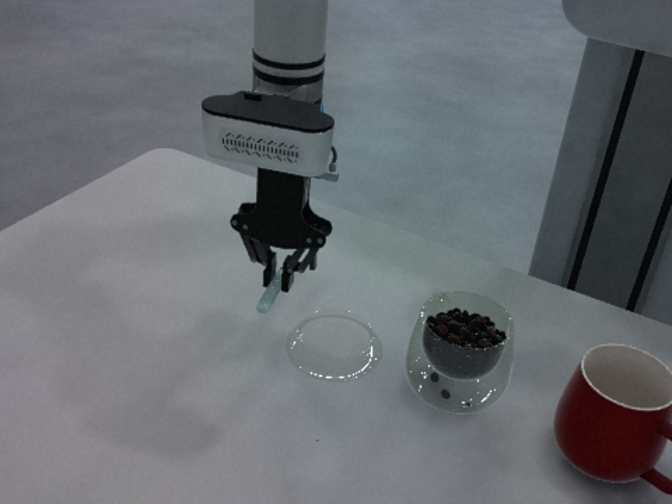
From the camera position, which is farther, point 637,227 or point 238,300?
point 637,227

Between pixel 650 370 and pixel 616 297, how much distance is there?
0.41m

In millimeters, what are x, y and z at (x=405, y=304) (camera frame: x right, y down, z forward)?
(72, 55, 823)

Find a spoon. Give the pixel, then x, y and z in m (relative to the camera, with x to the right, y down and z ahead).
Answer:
[263, 301], at (-0.065, 0.045, 0.720)

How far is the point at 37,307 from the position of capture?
774 millimetres

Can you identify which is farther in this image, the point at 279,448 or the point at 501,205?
the point at 501,205

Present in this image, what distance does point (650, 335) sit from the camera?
811 mm

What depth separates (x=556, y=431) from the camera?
65.6 centimetres

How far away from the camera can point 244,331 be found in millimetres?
768

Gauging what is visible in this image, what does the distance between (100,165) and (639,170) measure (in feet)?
6.33

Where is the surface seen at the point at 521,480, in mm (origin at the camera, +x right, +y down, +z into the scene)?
(151, 187, 638)

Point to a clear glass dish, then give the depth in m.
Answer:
(332, 354), 0.746 m

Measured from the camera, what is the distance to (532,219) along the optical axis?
2.46 meters

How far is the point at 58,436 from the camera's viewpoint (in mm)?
643

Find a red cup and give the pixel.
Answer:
[612, 426]

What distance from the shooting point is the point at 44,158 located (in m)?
2.53

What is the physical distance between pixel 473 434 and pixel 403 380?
0.279ft

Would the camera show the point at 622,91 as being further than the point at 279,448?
Yes

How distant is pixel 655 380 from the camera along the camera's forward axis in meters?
0.65

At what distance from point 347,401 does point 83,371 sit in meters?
0.23
